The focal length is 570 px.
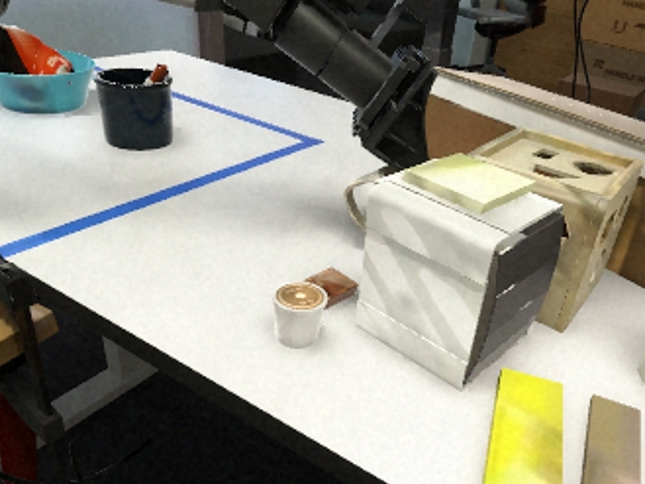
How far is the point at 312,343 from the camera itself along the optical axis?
494 mm

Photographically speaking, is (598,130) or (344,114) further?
(344,114)

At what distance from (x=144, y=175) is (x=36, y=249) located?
0.212 meters

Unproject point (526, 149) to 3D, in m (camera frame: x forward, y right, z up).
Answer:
(0.595, 0.217, 0.098)

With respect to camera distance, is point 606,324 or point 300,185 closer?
point 606,324

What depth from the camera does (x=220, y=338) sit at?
49.8 centimetres

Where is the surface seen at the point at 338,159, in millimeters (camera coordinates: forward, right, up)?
(897, 26, 127)

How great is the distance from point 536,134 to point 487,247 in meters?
0.286

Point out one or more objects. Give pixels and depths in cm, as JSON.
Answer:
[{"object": "blue bowl", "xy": [26, 87], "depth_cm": 91.7}]

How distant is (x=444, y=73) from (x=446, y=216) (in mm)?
440

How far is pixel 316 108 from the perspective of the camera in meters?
1.128

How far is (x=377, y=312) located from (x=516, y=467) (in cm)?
17.5

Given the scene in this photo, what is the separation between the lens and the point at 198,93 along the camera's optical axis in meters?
1.148

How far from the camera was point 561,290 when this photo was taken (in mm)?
519

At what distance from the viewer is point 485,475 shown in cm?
36.9

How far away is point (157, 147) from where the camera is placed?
2.850ft

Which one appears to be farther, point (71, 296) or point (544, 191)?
point (71, 296)

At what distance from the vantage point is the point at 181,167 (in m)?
0.820
